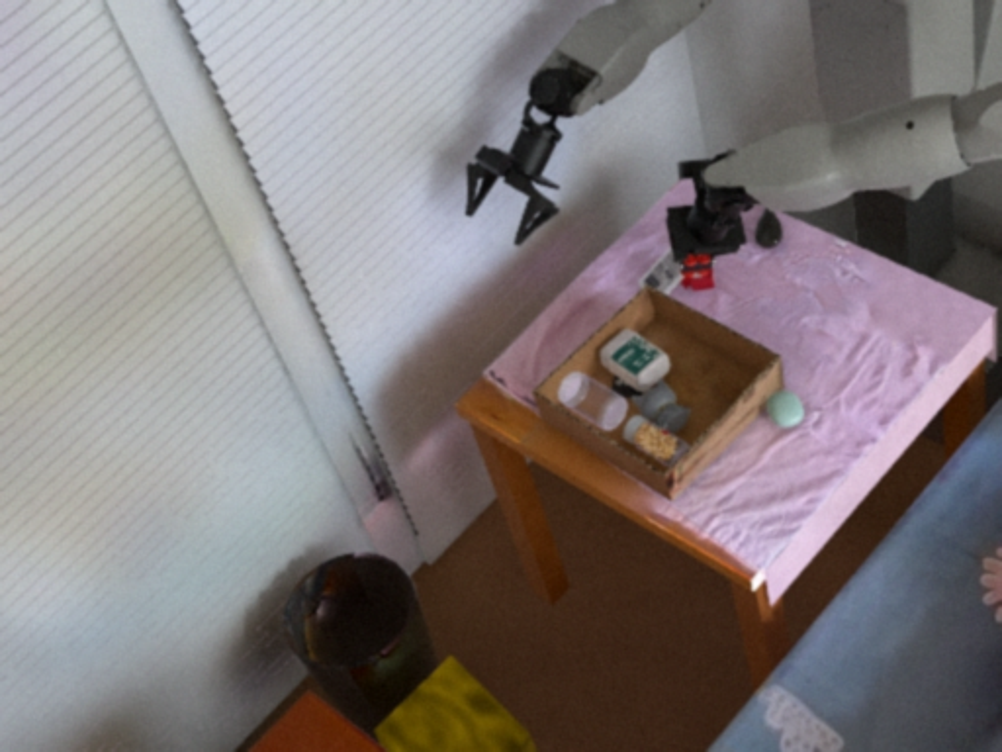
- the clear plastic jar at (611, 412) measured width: 0.2 ft
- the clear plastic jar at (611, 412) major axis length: 0.3 ft
